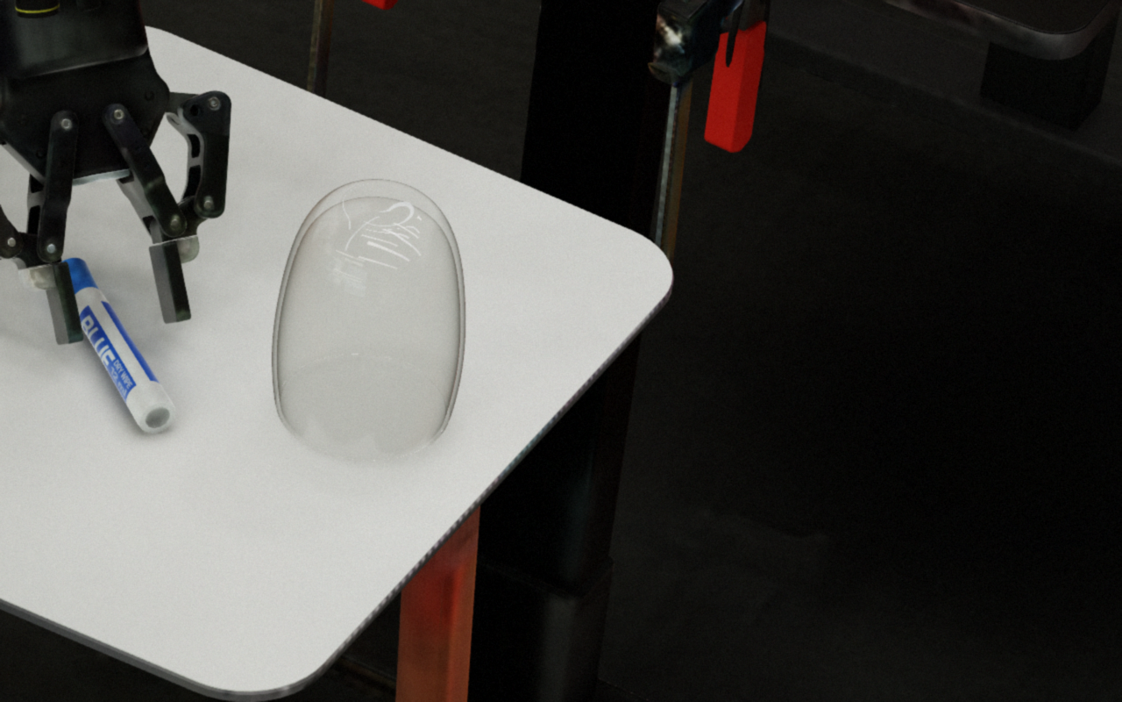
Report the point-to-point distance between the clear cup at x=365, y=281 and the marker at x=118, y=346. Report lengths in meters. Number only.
0.14
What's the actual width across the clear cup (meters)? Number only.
0.09
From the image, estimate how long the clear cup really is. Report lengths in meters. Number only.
0.13
